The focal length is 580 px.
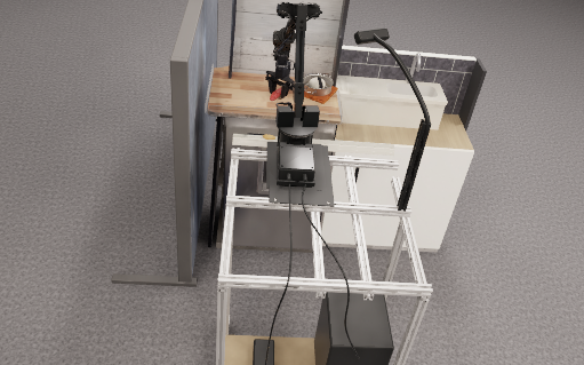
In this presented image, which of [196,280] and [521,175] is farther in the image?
[521,175]

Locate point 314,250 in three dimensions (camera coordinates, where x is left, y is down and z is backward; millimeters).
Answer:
(-53, 155, -1334)

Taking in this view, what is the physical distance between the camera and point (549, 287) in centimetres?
211.9

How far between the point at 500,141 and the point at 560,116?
1.710 ft

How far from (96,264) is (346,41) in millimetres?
2200

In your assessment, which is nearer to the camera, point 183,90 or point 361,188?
point 183,90

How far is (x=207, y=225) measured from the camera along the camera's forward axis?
2199 millimetres

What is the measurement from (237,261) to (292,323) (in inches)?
12.73

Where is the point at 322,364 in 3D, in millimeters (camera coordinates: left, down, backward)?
(-81, 477, -1520)

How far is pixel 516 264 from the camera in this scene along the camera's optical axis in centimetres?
219.6

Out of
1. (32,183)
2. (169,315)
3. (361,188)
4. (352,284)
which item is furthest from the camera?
(32,183)

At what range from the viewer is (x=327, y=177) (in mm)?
1511

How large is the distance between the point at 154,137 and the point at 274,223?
0.869m

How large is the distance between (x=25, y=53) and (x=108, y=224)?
1.432 m

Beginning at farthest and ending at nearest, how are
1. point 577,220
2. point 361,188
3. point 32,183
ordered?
point 577,220 > point 32,183 > point 361,188

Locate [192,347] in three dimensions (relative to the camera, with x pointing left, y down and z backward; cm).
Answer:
(30.4, 50.4, -177.9)

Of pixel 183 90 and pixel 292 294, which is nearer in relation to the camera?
pixel 183 90

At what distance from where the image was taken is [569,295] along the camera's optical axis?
2.098 metres

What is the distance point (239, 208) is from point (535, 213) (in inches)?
51.34

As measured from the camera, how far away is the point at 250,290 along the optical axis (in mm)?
1977

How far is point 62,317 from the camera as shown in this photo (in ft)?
5.968

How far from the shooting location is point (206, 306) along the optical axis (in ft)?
6.253

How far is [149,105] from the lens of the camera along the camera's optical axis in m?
2.802
